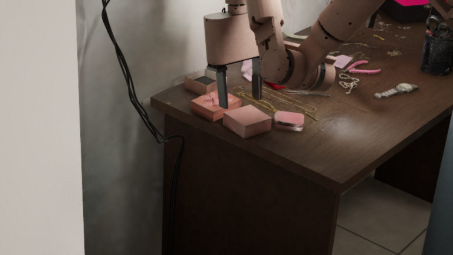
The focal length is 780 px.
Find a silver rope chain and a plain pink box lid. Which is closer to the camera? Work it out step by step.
Silver rope chain: pixel (352, 84), depth ≈ 187.4 cm
Plain pink box lid: pixel (242, 117), depth ≈ 163.9 cm
Depths: 163.9 < 187.4
Answer: plain pink box lid
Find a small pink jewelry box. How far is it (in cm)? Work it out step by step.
Location: (295, 123)
Edge pixels: (274, 119), (304, 123)
Apparent span = √((304 − 274)² + (123 − 119)²) = 30 px
True span ≈ 6.3 cm
Depth = focal length × true span / apparent span = 780 × 6.3 / 30 = 163.8 cm
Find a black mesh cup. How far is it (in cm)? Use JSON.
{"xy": [434, 68], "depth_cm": 195.3}
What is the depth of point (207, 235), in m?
1.858
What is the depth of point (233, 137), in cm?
163.9
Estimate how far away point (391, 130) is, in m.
1.690
